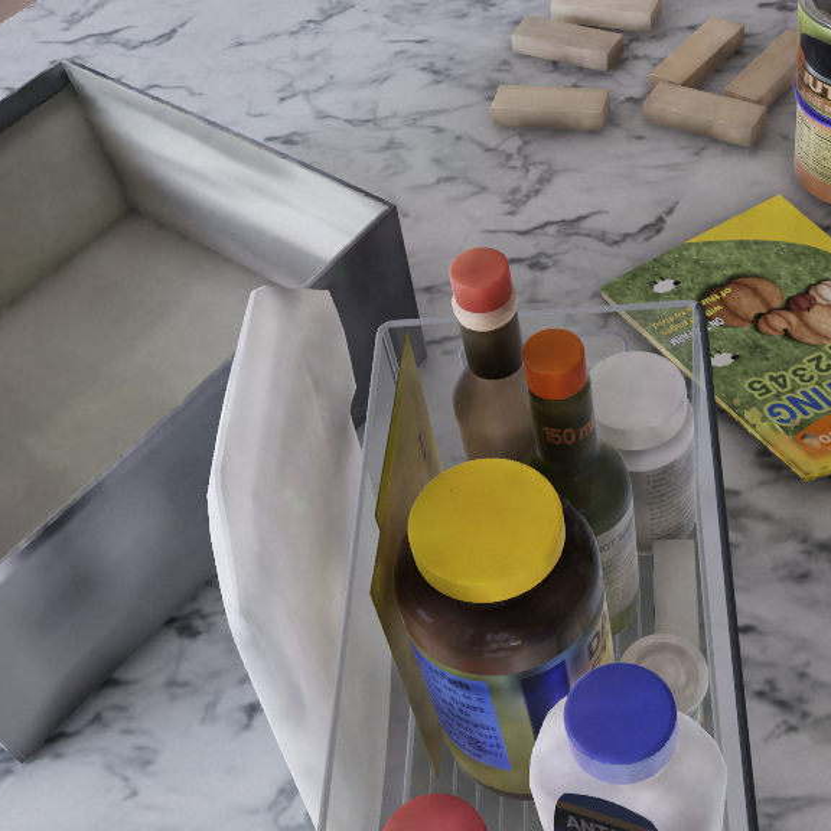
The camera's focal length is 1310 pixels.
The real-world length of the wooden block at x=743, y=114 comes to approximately 7.8 centimeters.
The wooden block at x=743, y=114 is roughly 3.0 centimeters across.
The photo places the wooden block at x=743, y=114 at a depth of 83.4 centimeters.
